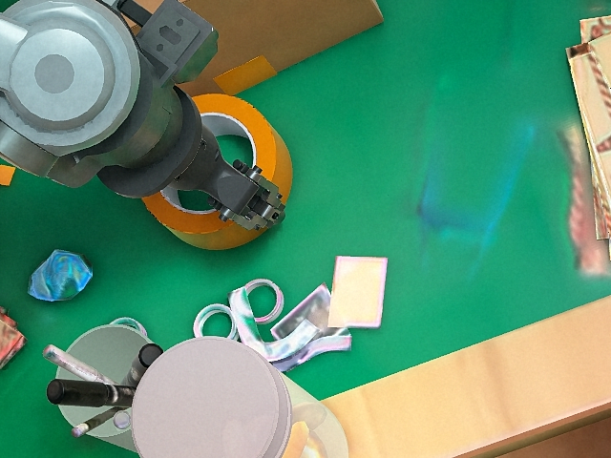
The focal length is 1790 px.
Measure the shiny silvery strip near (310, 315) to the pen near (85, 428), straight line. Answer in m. Roughly 0.20 m.
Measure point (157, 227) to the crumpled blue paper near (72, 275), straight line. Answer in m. Roughly 0.07 m.
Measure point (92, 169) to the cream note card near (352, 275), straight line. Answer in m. Roughly 0.27 m.
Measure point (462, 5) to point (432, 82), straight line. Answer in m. Roughly 0.07 m.
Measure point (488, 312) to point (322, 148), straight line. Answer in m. Roughly 0.19 m.
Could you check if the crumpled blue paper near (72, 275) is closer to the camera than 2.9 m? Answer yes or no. Yes
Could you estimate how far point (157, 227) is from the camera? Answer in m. That's 1.38 m.
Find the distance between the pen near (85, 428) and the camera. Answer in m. Roughly 1.22 m.
